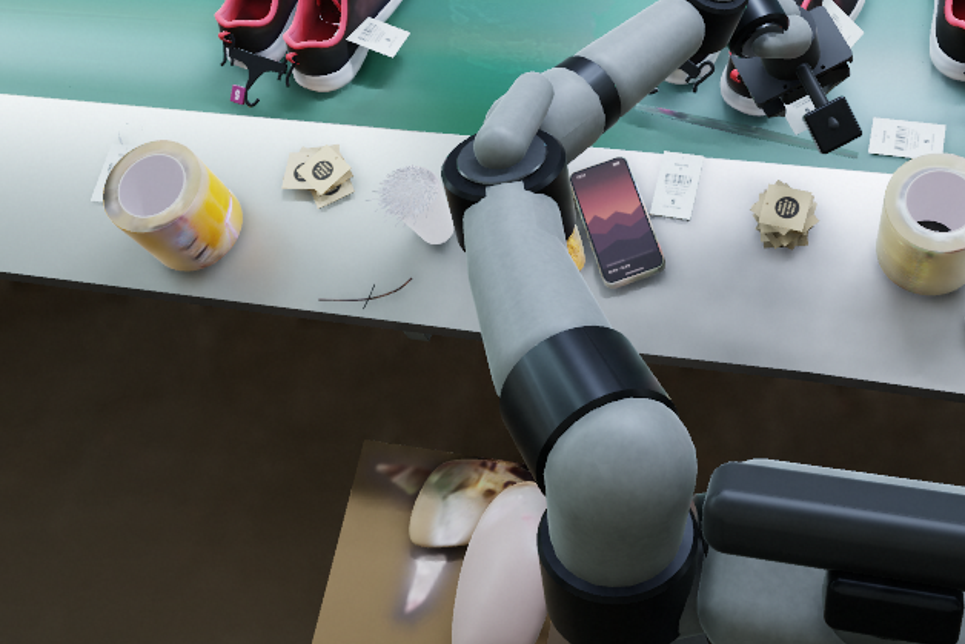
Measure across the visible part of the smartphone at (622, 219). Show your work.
Actual size: about 7.0 cm
Edges: (587, 232), (646, 211)
Size in pixels = sqrt((646 - 587)^2 + (232 - 211)^2) = 63 px
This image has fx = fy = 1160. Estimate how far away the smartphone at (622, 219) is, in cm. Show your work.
Distance from the camera = focal length * actual size / size in pixels = 1160 * 7.0 / 63 = 128.9 cm
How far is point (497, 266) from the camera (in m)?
0.722
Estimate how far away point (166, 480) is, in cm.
206.1
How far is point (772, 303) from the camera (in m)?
1.245
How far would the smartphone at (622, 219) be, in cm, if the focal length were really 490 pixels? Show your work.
Distance from the camera = focal length * actual size / size in pixels = 490 * 7.0 / 63 = 54.4 cm
